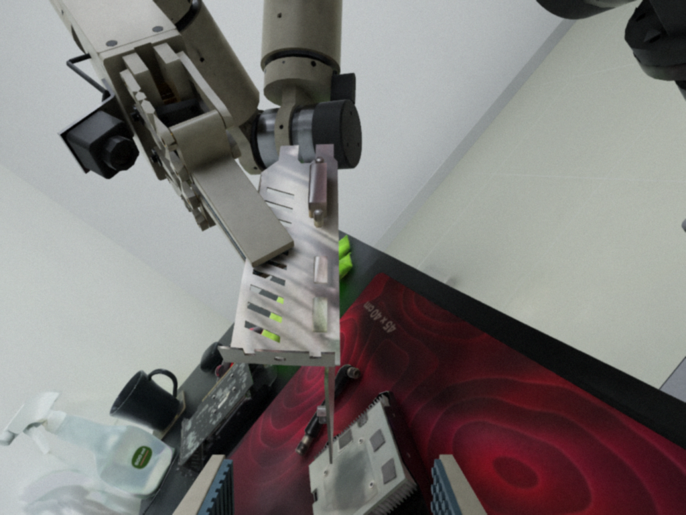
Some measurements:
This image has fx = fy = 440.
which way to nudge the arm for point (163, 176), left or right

Left, that's it.

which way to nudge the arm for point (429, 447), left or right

Right, that's it.

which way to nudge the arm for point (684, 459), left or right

Right, that's it.

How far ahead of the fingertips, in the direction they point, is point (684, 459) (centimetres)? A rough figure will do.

It's 7 cm.

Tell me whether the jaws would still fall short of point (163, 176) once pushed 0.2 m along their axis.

No

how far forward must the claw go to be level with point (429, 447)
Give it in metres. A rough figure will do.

Roughly 0.19 m ahead of the tips.

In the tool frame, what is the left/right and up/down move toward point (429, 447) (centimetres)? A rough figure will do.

To center point (429, 447) on the tool axis, the gripper moves 7 cm to the right and 10 cm down.

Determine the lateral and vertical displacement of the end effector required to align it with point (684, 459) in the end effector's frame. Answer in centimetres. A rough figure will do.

Move 18 cm to the right and 4 cm down.

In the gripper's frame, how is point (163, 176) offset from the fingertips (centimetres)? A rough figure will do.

In the end effector's own frame, reaching point (163, 176) takes a move of 11 cm to the left, 11 cm up and 13 cm forward.

